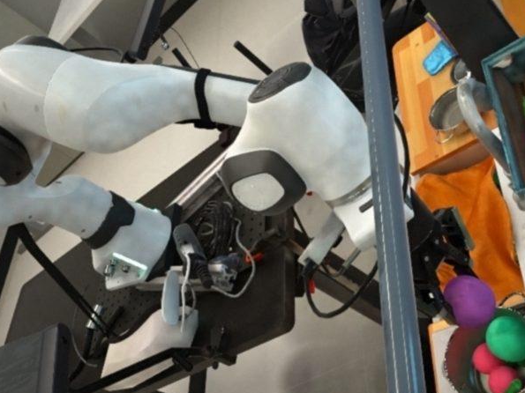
To fit around the purple ball near (468, 290), the fingers should spread 5.1 centimeters.
The range from the camera to the green rounded toy near (501, 332) is 74.8 centimeters.
